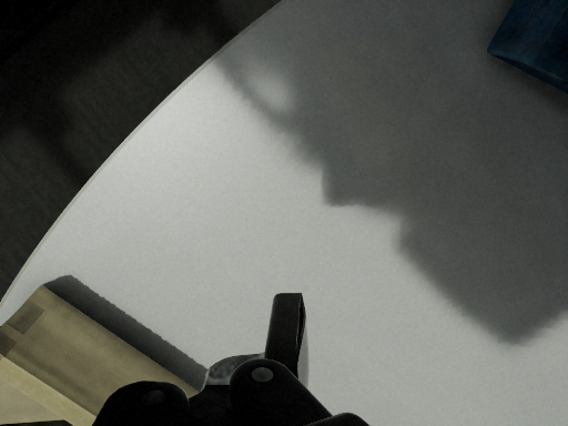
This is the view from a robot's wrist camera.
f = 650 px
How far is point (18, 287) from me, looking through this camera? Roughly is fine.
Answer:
0.28 meters
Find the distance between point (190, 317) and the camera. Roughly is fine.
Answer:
0.28 meters
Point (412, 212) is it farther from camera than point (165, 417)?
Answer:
yep
